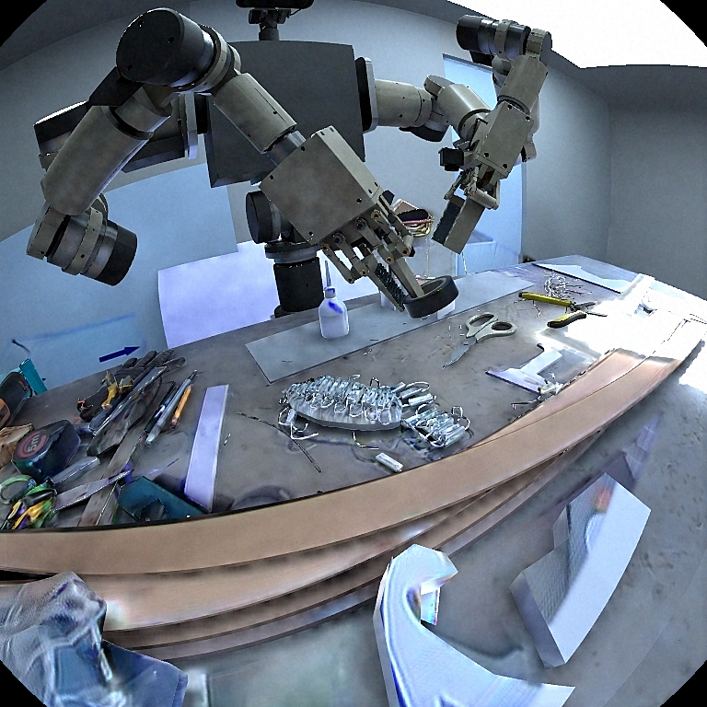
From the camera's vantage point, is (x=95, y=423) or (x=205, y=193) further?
(x=205, y=193)

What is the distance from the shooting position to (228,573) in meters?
0.15

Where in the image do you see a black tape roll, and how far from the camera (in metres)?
(443, 287), 0.300 metres

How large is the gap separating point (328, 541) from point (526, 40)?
53.5 centimetres

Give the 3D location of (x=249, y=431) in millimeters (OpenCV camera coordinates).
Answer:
(-110, 82, 323)

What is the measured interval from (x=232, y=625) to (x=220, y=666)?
0.04 m

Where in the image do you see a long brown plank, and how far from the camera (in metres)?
(531, 443), 0.220 metres

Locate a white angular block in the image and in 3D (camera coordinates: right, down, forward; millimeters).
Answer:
(602, 556), at (156, 127, 130)

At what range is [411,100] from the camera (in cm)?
56.0

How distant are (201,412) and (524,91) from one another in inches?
20.98

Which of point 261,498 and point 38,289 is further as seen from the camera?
point 38,289

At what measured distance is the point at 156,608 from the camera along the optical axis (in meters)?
0.12

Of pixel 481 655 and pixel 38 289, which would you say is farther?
pixel 38 289

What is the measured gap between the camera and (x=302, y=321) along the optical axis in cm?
57.1

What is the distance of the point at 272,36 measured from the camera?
40.3cm

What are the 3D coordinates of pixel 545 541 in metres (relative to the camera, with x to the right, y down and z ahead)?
(0.138, 0.136, 0.176)

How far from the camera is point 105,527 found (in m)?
0.17

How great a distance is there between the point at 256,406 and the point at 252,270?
1037mm

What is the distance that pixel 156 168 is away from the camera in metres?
1.35

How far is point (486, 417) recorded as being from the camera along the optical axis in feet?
1.00
